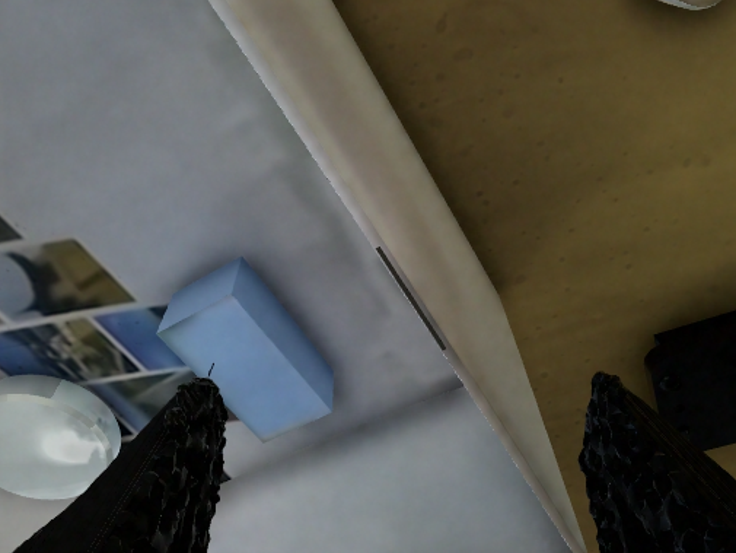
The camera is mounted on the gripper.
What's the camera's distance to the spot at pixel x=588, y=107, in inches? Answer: approximately 10.3in
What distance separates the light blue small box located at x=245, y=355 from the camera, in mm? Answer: approximately 227mm
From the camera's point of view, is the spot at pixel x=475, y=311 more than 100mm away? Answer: yes
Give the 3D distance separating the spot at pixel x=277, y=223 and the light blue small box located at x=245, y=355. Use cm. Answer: approximately 4.9cm
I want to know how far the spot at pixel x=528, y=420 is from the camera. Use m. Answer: approximately 0.193m
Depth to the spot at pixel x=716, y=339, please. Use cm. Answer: approximately 29.5cm
